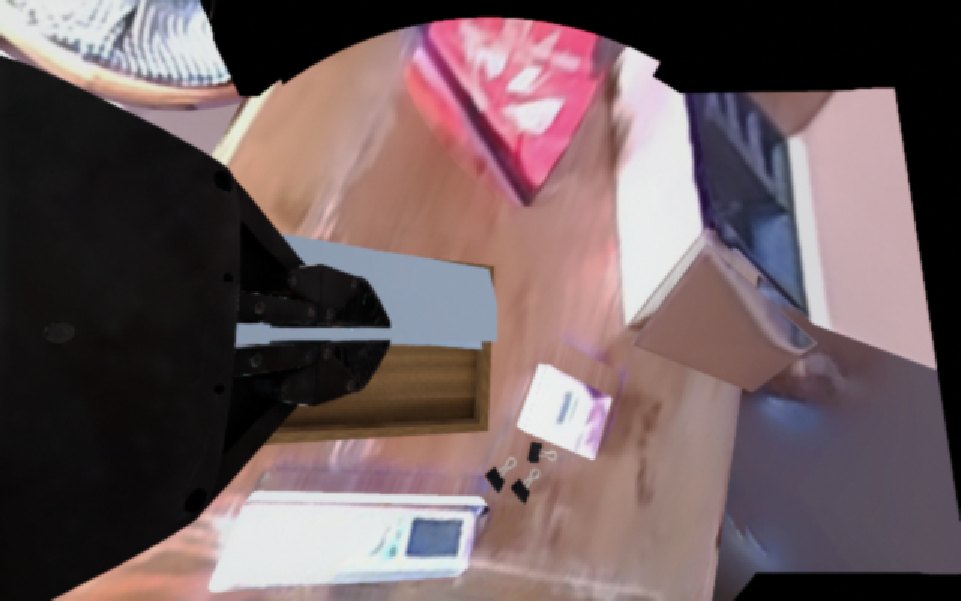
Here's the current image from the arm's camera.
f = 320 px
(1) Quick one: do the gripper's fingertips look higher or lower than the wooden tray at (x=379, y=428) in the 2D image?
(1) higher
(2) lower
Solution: 1
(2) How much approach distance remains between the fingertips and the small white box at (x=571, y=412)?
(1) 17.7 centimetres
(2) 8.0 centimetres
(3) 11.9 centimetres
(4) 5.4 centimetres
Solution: 1
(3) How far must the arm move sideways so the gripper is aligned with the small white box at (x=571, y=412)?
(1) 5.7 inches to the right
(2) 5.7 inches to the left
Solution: 1
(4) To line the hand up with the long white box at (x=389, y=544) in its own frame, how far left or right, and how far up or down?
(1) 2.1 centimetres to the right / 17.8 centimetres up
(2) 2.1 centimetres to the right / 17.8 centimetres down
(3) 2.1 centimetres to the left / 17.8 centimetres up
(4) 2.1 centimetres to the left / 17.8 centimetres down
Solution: 4
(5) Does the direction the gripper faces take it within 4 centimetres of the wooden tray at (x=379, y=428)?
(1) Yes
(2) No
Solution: 2
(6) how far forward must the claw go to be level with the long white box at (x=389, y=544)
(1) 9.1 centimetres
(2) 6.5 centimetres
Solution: 1
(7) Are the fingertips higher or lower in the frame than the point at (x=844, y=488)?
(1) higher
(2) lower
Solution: 1
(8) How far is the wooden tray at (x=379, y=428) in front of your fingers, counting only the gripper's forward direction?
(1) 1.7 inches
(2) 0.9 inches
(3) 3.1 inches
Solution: 3
